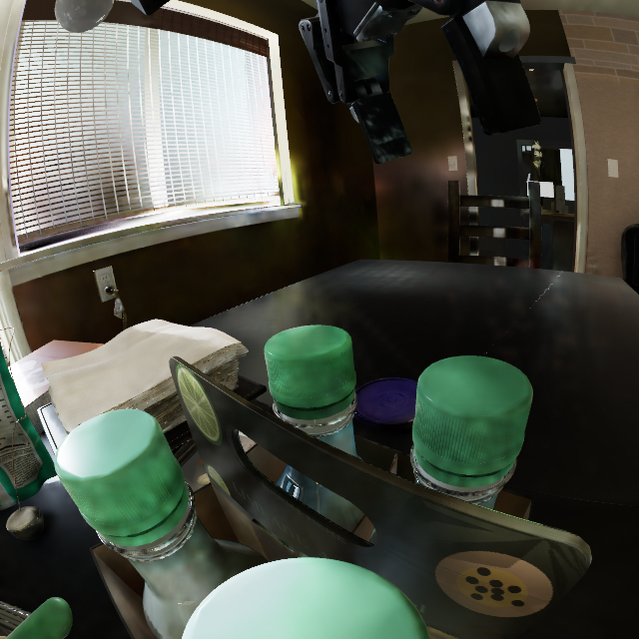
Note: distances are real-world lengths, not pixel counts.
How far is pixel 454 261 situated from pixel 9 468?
1.440 meters

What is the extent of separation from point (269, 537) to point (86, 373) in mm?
268

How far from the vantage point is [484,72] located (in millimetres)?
64

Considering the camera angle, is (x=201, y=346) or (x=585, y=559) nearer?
(x=585, y=559)

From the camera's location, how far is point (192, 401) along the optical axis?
8.6 centimetres

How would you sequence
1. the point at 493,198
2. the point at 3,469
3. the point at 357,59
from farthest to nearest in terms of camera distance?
the point at 493,198 → the point at 3,469 → the point at 357,59

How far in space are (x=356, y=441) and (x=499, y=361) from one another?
0.262ft

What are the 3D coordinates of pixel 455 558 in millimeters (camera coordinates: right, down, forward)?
(20, 35, 36)

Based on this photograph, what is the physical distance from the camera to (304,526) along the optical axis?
6.3 cm

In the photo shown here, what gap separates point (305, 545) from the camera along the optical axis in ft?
0.222

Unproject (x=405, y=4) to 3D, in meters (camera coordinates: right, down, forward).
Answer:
(0.032, -0.118, 0.078)

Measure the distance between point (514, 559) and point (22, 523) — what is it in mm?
318

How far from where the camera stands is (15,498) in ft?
0.601

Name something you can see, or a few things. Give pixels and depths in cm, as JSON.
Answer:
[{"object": "chair", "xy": [458, 199], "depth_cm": 122.3}]

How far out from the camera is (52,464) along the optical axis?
22.9 centimetres

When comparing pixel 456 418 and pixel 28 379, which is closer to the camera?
pixel 456 418

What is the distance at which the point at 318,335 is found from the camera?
0.304 feet

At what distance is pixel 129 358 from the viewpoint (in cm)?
28.7
